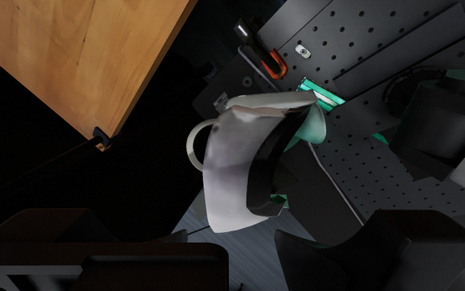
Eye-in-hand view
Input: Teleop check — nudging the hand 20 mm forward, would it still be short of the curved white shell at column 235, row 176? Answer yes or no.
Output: Yes
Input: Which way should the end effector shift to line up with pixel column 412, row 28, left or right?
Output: Pixel column 412, row 28 is positioned to the gripper's right.
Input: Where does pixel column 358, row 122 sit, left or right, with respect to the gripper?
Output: In the photo, pixel column 358, row 122 is found to the right of the gripper.
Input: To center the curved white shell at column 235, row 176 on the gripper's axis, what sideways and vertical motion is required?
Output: To line the gripper up with the curved white shell at column 235, row 176, it should move 5 mm right and 33 mm up.
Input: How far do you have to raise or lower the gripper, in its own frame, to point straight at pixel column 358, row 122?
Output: In the end effector's frame, the vertical correction needed to align with pixel column 358, row 122 is 44 mm up.
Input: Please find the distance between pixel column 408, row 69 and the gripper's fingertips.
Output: The Euclidean distance from the gripper fingertips to pixel column 408, row 69 is 298 mm.
